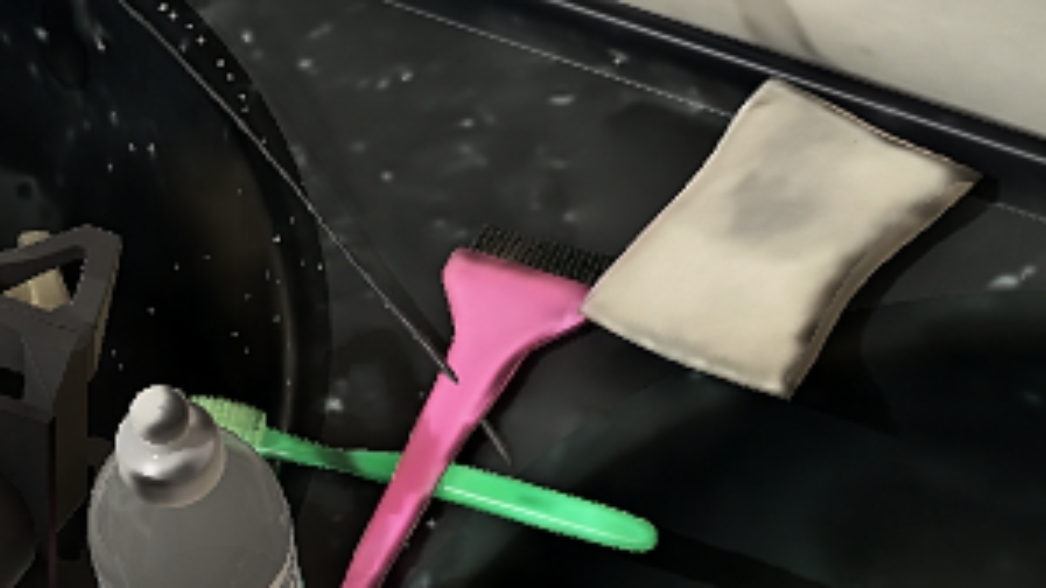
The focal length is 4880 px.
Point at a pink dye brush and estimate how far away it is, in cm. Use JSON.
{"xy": [550, 281], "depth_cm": 178.6}
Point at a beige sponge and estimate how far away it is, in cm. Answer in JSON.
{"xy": [743, 299], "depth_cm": 174.6}
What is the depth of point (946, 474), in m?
1.823
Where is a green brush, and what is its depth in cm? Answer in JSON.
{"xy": [631, 533], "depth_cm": 173.3}
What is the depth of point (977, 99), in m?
1.766
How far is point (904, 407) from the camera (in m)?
1.796
